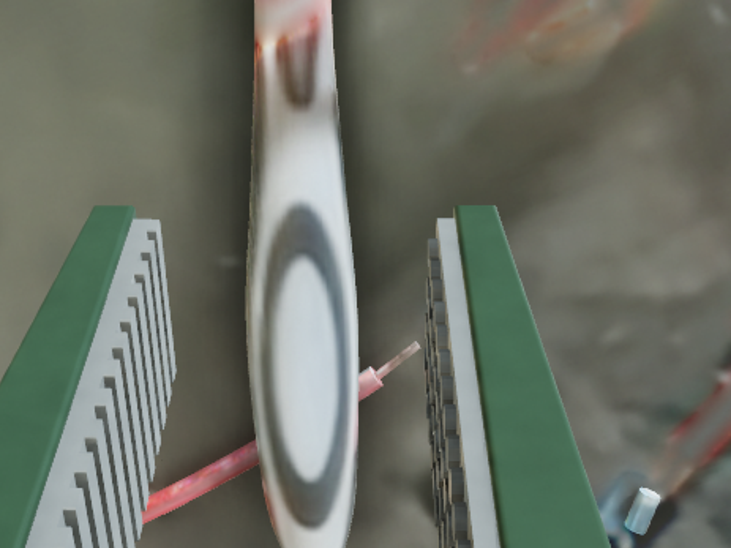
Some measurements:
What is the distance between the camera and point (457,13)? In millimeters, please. About 167 millimeters from the camera.
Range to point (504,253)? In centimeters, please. It's roughly 12.0 centimeters from the lens.
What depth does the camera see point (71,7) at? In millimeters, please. 167 millimeters.
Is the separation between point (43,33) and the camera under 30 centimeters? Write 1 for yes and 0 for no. 1
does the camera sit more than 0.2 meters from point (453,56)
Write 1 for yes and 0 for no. 0
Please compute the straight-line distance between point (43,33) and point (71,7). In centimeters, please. That's roughly 0.6 centimeters.
